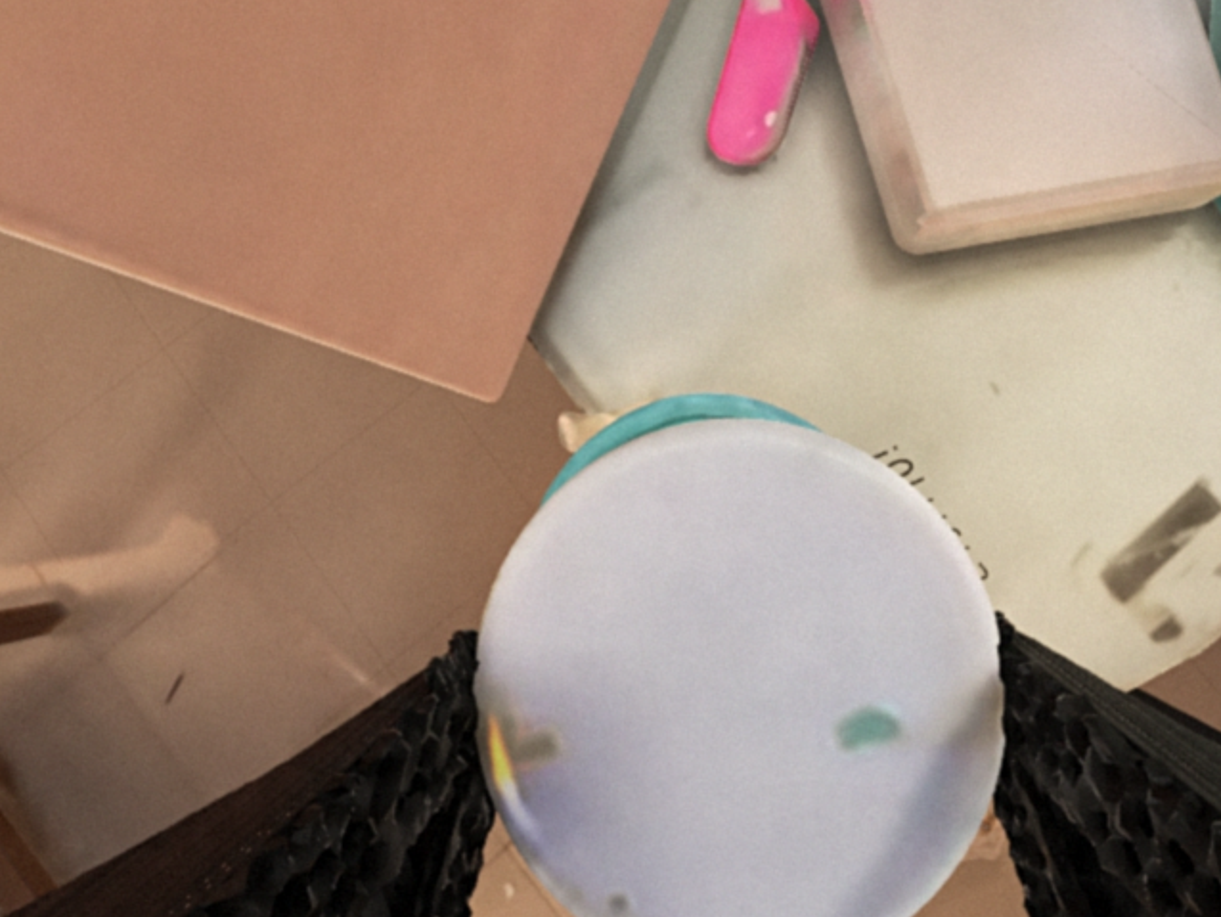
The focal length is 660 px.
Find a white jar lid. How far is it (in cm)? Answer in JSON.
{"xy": [651, 724], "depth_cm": 8.2}
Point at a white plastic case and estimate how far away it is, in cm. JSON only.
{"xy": [996, 108], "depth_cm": 17.2}
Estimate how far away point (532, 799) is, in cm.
8.2
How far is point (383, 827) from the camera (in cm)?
6.2
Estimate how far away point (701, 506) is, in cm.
8.5
